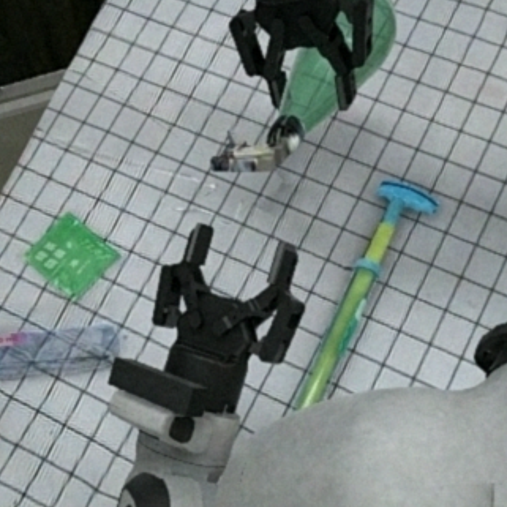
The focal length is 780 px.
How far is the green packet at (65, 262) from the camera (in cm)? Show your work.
Physical size: about 8.8 cm
Edges: (49, 282), (92, 232)
Size in the image = sqrt((92 - 49)^2 + (282 - 232)^2) = 66 px
Distance = focal length * physical size / size in the image = 780 * 8.8 / 66 = 104.0 cm
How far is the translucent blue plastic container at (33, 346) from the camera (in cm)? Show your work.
Physical size: about 5.3 cm
Edges: (37, 330), (41, 371)
Size in the image = sqrt((41 - 37)^2 + (371 - 330)^2) = 41 px
Distance = focal length * physical size / size in the image = 780 * 5.3 / 41 = 100.8 cm
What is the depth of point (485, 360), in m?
0.369
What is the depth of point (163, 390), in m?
0.655
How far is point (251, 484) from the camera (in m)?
0.386
